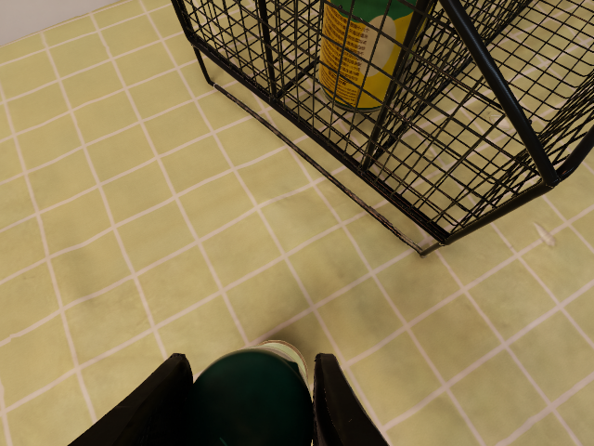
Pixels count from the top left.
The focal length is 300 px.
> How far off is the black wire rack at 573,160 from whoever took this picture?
9.8 cm.
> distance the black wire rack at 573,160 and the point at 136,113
27.8 cm.
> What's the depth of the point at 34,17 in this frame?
27.4 cm.
